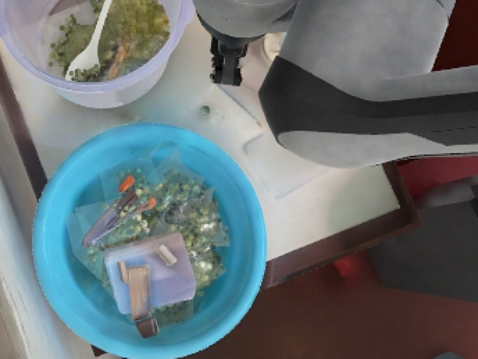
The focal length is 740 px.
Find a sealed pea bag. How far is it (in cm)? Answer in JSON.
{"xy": [210, 265], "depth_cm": 81.3}
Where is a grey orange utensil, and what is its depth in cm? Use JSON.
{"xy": [95, 235], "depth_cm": 81.9}
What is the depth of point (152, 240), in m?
0.81
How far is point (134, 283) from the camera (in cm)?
79.5
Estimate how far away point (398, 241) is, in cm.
120.6
